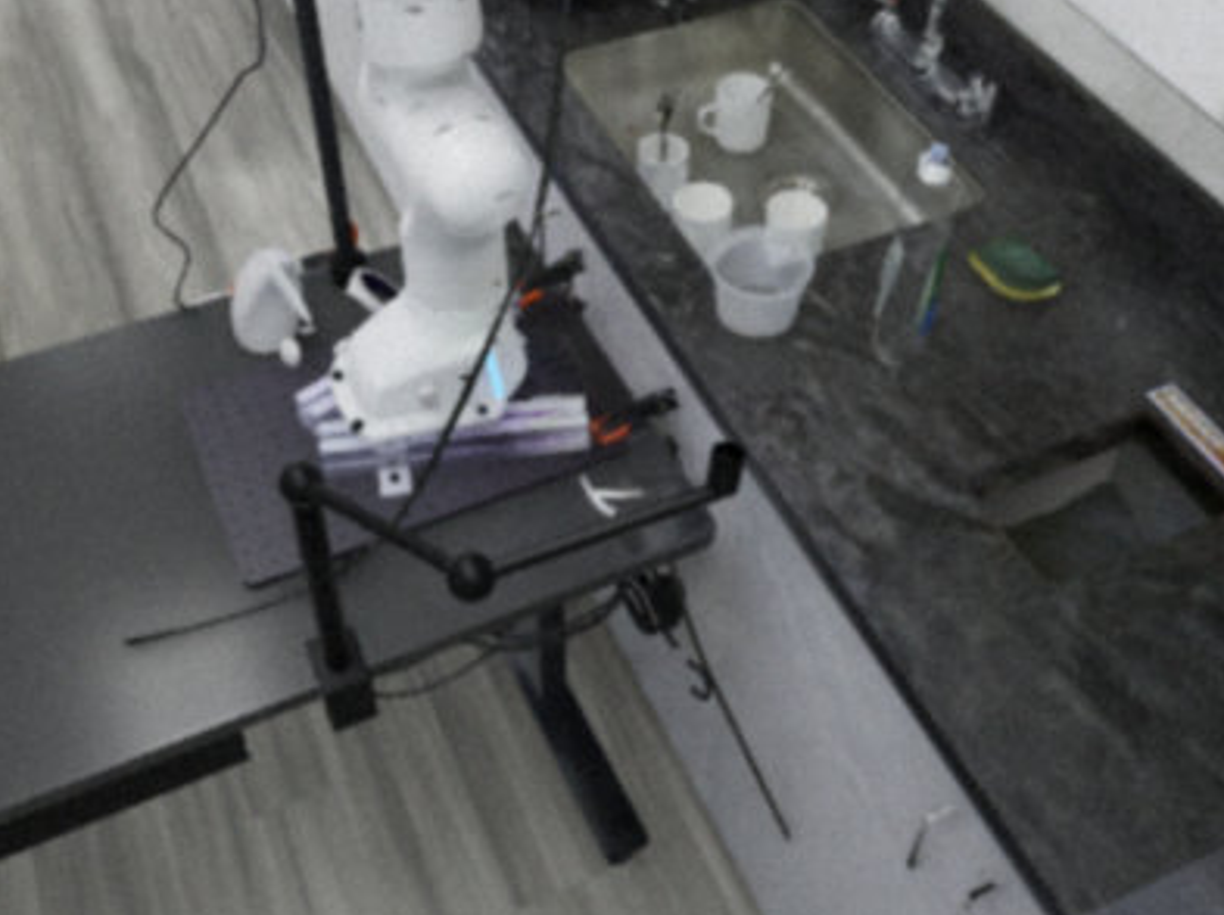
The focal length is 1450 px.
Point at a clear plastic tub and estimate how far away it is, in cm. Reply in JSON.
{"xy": [767, 284], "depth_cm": 169.5}
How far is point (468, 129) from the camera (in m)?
1.363
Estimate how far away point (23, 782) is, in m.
1.381
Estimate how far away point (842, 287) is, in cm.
169.5
